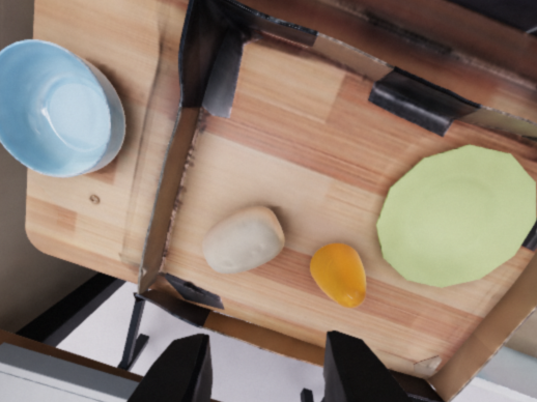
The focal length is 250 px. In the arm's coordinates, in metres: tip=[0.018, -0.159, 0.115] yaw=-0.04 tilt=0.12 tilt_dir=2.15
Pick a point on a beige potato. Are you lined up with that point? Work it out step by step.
Beige potato: at (222, 247)
Going straight down, the gripper lands at: (268, 259)
Error right in the image: about -0.028 m
Error up in the image: about 0.010 m
Image right, in the arm's axes = (cos(yaw), sin(yaw)) = (cos(-0.04), sin(-0.04)) = (0.999, -0.040)
Image up, in the arm's axes = (-sin(yaw), cos(yaw)) = (0.040, 0.999)
Move = error right * image right + error up * image up = -0.028 * (0.999, -0.040) + 0.010 * (0.040, 0.999) = (-0.028, 0.011) m
New position = tip + move = (0.018, -0.159) + (-0.028, 0.011) = (-0.010, -0.148) m
Length of the move = sqrt((-0.028)^2 + 0.011^2) = 0.030 m
Lined up (within 0.02 m)? 0.030 >= 0.02, so no
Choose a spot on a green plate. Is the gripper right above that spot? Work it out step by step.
Green plate: at (432, 218)
Going straight down, the gripper lands at: (268, 259)
Error right in the image: about 0.111 m
Error up in the image: about 0.020 m
Image right, in the arm's axes = (cos(yaw), sin(yaw)) = (cos(-0.04), sin(-0.04)) = (0.999, -0.040)
Image up, in the arm's axes = (-sin(yaw), cos(yaw)) = (0.040, 0.999)
Move = error right * image right + error up * image up = 0.111 * (0.999, -0.040) + 0.020 * (0.040, 0.999) = (0.112, 0.016) m
New position = tip + move = (0.018, -0.159) + (0.112, 0.016) = (0.130, -0.143) m
Length of the move = sqrt(0.112^2 + 0.016^2) = 0.113 m
Lined up (within 0.02 m)? 0.113 >= 0.02, so no
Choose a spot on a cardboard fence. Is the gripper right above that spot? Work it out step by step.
Cardboard fence: at (200, 42)
Going straight down, the gripper lands at: (268, 259)
Error right in the image: about -0.041 m
Error up in the image: about 0.122 m
Image right, in the arm's axes = (cos(yaw), sin(yaw)) = (cos(-0.04), sin(-0.04)) = (0.999, -0.040)
Image up, in the arm's axes = (-sin(yaw), cos(yaw)) = (0.040, 0.999)
Move = error right * image right + error up * image up = -0.041 * (0.999, -0.040) + 0.122 * (0.040, 0.999) = (-0.036, 0.124) m
New position = tip + move = (0.018, -0.159) + (-0.036, 0.124) = (-0.018, -0.035) m
Length of the move = sqrt((-0.036)^2 + 0.124^2) = 0.129 m
Lined up (within 0.02 m)? 0.129 >= 0.02, so no
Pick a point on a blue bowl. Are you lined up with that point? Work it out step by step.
Blue bowl: at (80, 109)
Going straight down, the gripper lands at: (268, 259)
Error right in the image: about -0.126 m
Error up in the image: about 0.091 m
Image right, in the arm's axes = (cos(yaw), sin(yaw)) = (cos(-0.04), sin(-0.04)) = (0.999, -0.040)
Image up, in the arm's axes = (-sin(yaw), cos(yaw)) = (0.040, 0.999)
Move = error right * image right + error up * image up = -0.126 * (0.999, -0.040) + 0.091 * (0.040, 0.999) = (-0.122, 0.096) m
New position = tip + move = (0.018, -0.159) + (-0.122, 0.096) = (-0.104, -0.063) m
Length of the move = sqrt((-0.122)^2 + 0.096^2) = 0.155 m
Lined up (within 0.02 m)? 0.155 >= 0.02, so no
